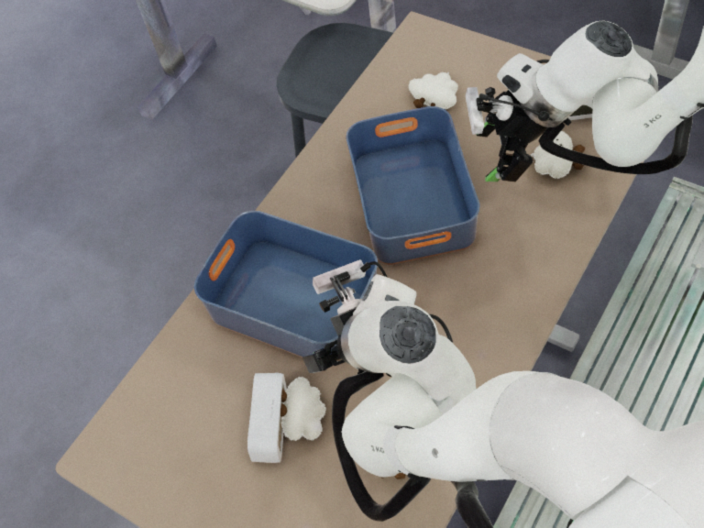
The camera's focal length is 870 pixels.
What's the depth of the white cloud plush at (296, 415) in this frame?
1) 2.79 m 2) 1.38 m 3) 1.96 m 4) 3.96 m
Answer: 2
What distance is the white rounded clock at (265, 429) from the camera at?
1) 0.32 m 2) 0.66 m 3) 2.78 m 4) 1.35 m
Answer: 4
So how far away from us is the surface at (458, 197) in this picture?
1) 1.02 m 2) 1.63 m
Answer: 2
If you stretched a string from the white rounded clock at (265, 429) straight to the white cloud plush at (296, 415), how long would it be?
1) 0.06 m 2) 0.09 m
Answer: 1
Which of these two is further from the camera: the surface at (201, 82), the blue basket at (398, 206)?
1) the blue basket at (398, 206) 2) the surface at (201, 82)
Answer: 2
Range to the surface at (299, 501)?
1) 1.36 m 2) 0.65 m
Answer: 1
